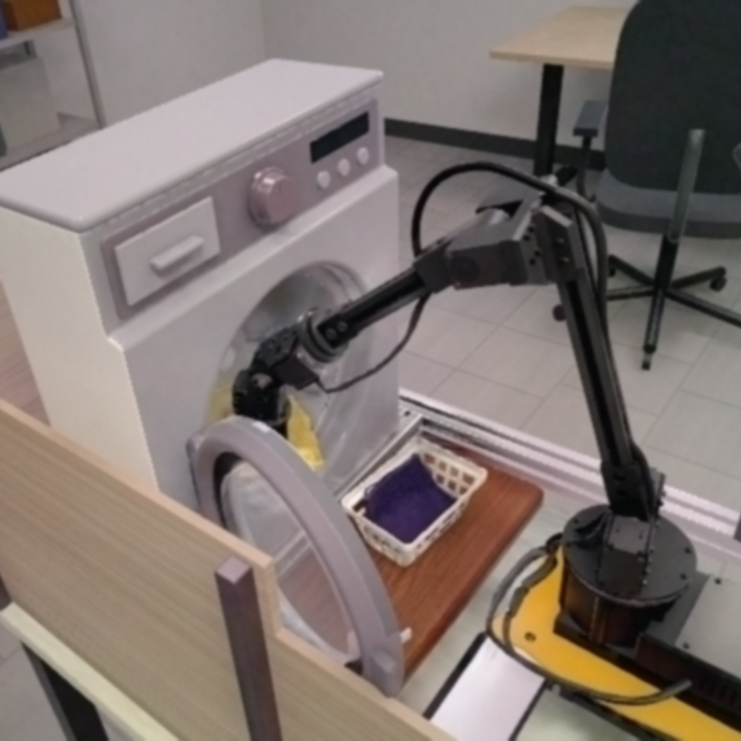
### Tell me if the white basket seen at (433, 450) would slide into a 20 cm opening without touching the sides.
yes

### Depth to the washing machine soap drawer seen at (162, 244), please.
59.7 cm

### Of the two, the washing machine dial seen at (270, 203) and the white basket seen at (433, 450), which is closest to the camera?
the washing machine dial

